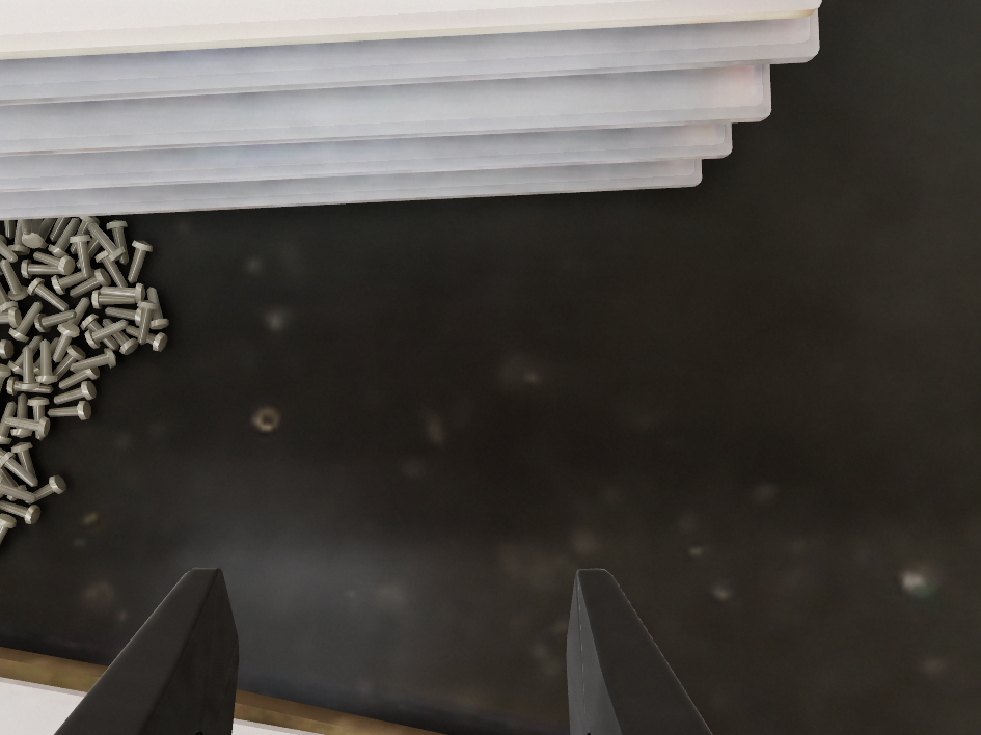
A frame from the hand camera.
Tell me which way, left or right, the TCP should go for pixel (170, 107).
1: left 2: right
Answer: 1
Distance the end effector must still advance to draw level with pixel (52, 117)?
1: 7.5 cm 2: 12.7 cm
Answer: 1
Give the along-axis distance from the fingertip plane to pixel (170, 107).
1: 7.6 cm 2: 3.7 cm
Answer: 1
side-to-side offset of pixel (52, 117) from fingertips
1: left: 5.4 cm 2: right: 5.4 cm
Answer: 1
